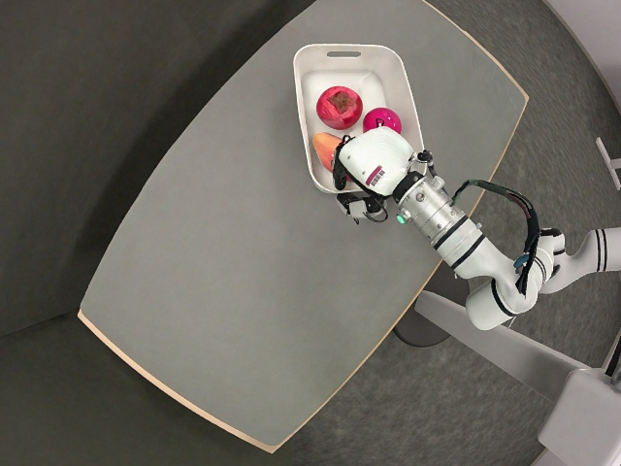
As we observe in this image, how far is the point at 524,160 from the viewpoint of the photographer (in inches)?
56.29

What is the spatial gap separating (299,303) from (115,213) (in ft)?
2.278

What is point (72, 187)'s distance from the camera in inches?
19.57

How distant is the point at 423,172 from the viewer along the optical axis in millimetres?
453

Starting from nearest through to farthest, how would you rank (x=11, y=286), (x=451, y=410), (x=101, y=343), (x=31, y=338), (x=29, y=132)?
(x=29, y=132), (x=11, y=286), (x=31, y=338), (x=101, y=343), (x=451, y=410)

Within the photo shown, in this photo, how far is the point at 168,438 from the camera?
669 mm

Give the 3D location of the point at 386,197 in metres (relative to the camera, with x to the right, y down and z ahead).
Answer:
(0.097, -0.045, 0.345)

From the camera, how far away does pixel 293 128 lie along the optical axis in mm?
523

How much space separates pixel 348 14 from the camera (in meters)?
0.522

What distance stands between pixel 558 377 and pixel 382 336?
17.38 inches

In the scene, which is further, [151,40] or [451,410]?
[451,410]

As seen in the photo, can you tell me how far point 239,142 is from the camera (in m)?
0.515

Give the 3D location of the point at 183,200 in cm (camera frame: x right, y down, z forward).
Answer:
(-25.0, -6.4, 50.9)

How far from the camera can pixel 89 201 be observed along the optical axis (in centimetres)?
59.7

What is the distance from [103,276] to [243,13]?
0.775 meters

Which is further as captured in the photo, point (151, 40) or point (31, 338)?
point (31, 338)

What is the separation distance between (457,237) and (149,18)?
2.136ft
